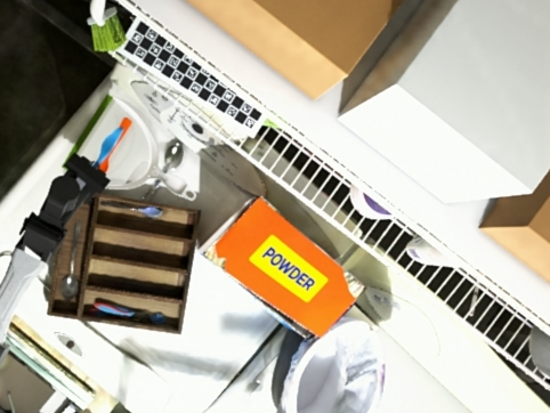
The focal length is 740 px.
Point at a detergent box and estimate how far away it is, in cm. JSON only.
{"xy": [301, 307], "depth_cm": 147.3}
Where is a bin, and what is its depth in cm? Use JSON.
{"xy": [313, 388], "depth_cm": 173.6}
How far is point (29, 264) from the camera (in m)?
1.421
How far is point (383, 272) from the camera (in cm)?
165.9
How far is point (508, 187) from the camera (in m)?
0.868
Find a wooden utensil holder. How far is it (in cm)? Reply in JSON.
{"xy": [107, 269], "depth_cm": 172.2}
